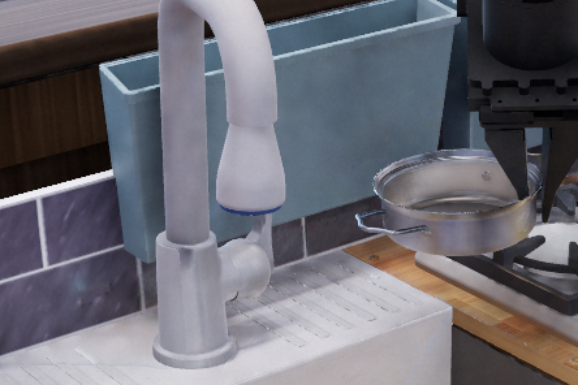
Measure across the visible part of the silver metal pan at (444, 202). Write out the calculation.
True size ≈ 8.8 cm
Edge pixels: (381, 202), (536, 202)
Apparent size = 536 − 381 = 155 px
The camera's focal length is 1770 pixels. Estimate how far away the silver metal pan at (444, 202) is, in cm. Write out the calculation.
Depth = focal length × true size / apparent size = 1770 × 8.8 / 155 = 100.5 cm
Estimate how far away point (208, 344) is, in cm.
104.0
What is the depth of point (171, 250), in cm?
101.9
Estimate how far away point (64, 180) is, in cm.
122.1
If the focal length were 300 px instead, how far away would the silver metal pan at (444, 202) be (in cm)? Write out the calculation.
Depth = focal length × true size / apparent size = 300 × 8.8 / 155 = 17.0 cm
